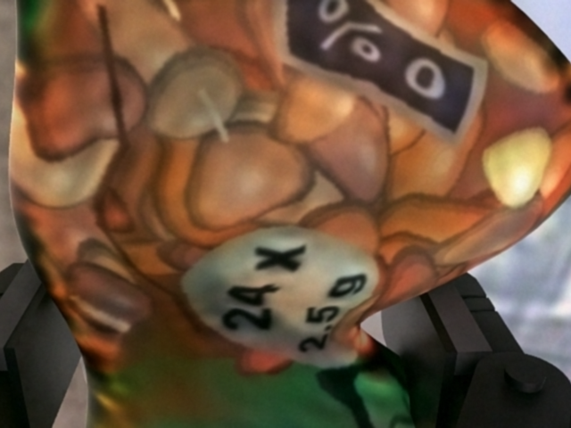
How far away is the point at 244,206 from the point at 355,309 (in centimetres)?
2.7

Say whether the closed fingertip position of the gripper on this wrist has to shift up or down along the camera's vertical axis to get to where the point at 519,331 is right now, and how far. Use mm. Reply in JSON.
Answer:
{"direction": "down", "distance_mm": 21}

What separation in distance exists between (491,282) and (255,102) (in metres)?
0.129

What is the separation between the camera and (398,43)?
8.7 cm

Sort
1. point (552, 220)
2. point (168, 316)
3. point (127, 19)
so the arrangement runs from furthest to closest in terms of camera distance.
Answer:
1. point (552, 220)
2. point (168, 316)
3. point (127, 19)

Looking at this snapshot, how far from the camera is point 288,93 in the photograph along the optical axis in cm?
8.5

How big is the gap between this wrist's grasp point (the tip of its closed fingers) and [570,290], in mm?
114

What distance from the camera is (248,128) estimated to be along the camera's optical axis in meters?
0.087

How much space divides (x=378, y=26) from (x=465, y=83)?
0.014 metres

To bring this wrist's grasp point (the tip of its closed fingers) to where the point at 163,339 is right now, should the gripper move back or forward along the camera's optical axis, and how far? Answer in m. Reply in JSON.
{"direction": "back", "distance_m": 0.026}

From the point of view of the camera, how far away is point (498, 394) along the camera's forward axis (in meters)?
0.085

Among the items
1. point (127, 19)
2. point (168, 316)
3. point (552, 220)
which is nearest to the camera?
point (127, 19)

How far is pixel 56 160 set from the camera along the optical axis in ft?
0.289

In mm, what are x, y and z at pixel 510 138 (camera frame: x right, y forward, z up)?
(31, 94, 11)

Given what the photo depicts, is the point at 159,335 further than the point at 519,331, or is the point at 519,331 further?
the point at 519,331

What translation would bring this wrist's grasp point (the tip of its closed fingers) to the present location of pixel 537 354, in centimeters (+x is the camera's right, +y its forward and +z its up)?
(8.6, 7.5, -2.9)

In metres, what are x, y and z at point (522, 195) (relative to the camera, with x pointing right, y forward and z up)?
(0.035, 0.099, 0.003)

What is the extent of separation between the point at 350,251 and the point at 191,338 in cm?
2.9

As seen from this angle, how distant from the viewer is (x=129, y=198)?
3.50 inches

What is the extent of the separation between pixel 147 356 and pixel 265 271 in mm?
26

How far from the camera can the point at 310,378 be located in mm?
109

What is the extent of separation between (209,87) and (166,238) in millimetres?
21

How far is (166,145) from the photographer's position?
0.288 feet

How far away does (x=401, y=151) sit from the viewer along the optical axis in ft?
0.292

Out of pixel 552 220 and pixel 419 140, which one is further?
pixel 552 220

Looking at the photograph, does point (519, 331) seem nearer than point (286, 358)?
No

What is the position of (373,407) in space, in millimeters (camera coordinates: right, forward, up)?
(15, 111, -32)
